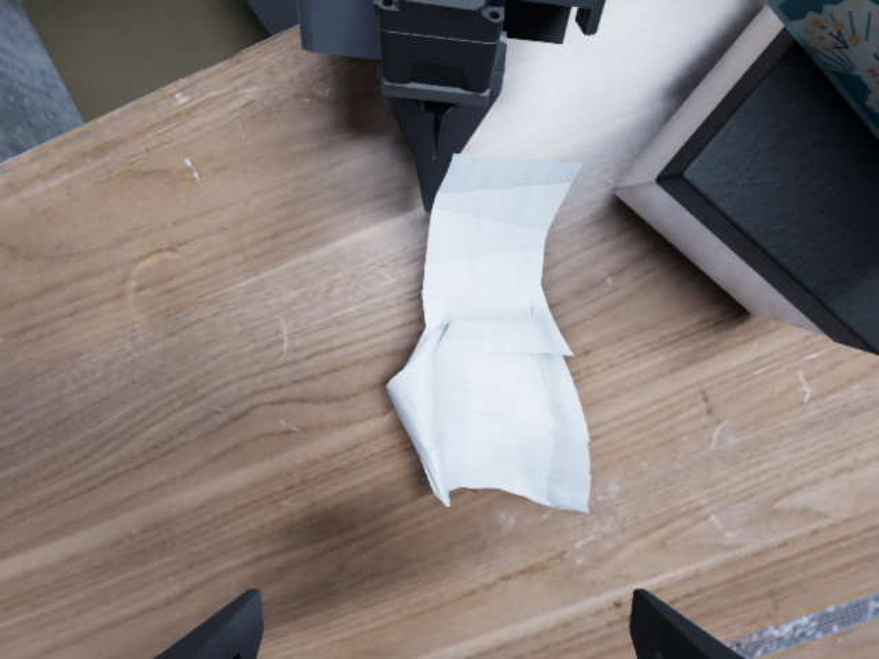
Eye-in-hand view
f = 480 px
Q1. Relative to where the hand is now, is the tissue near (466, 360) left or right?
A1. To reach the tissue near (466, 360), the hand has to go right.

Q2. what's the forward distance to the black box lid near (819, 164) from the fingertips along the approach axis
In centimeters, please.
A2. The fingertips would come level with the black box lid near (819, 164) after a forward move of 8.5 centimeters.

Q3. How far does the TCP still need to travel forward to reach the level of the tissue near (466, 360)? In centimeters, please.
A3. Only counting the approach direction, the tissue near (466, 360) is forward of the fingertip plane by 16.4 centimeters.

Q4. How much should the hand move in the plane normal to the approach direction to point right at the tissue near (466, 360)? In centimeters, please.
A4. To center the tissue near (466, 360) on the tool axis, the gripper moves 1.4 centimeters right and 1.8 centimeters up.

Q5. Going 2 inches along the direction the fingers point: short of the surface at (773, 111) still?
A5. Yes

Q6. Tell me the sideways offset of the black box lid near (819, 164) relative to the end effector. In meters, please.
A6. The left-right offset of the black box lid near (819, 164) with respect to the end effector is 0.142 meters right.

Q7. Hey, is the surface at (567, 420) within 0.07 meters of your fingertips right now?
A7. No

